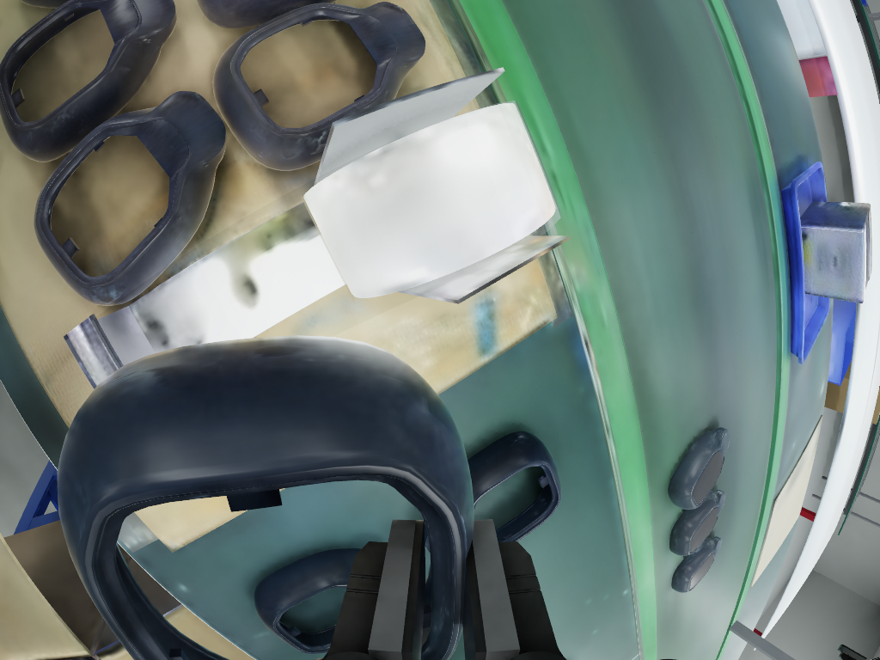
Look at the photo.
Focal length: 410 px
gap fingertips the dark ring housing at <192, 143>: 21 cm
